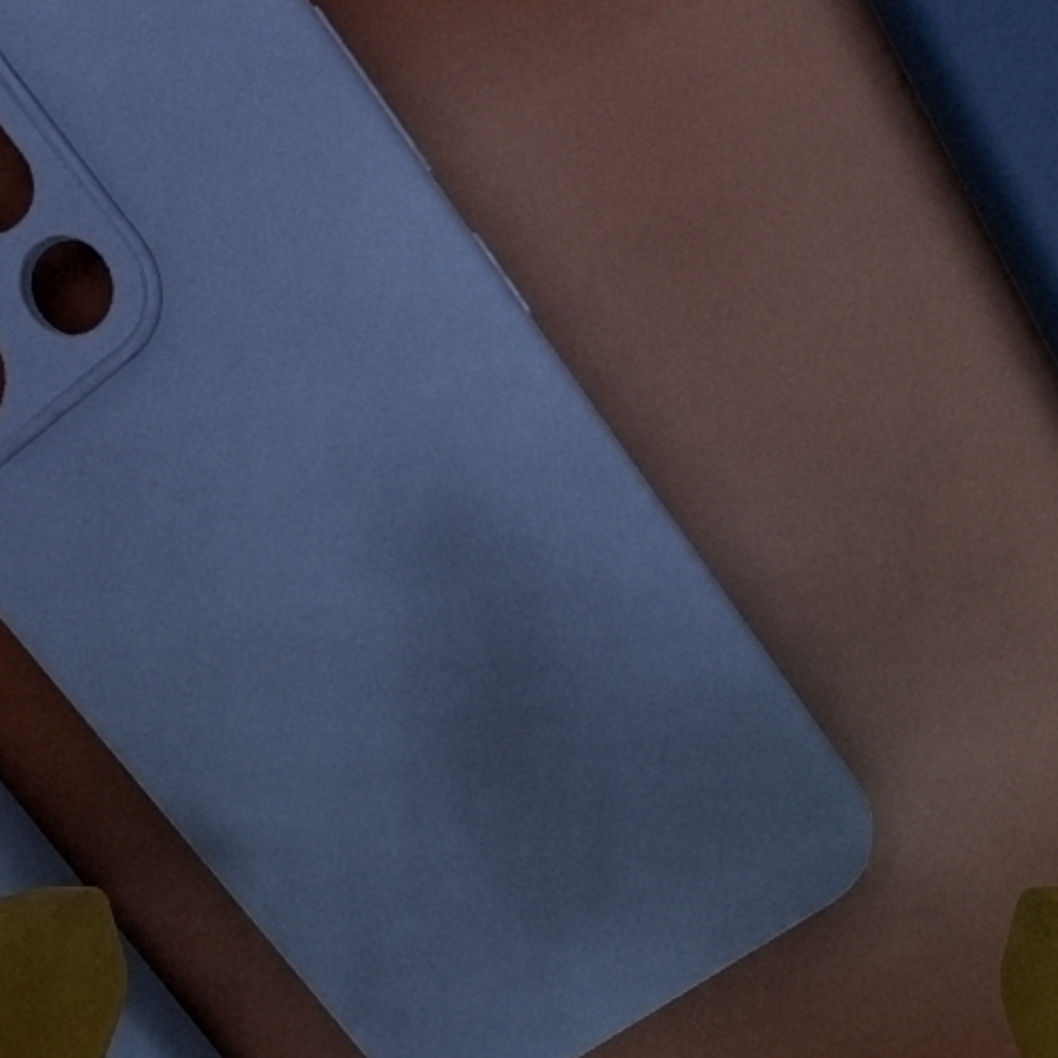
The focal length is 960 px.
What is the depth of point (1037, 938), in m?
0.087
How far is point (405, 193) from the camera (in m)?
0.105
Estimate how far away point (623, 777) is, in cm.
11.7
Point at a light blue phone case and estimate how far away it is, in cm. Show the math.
Pixel: (301, 504)
Opposite edges: (35, 658), (523, 298)
Span in pixels = √((523 − 35)² + (658 − 298)²) = 606 px
Actual span ≈ 7.2 cm
Distance from the camera = focal length × actual span / span in pixels = 960 × 7.2 / 606 = 11.4 cm
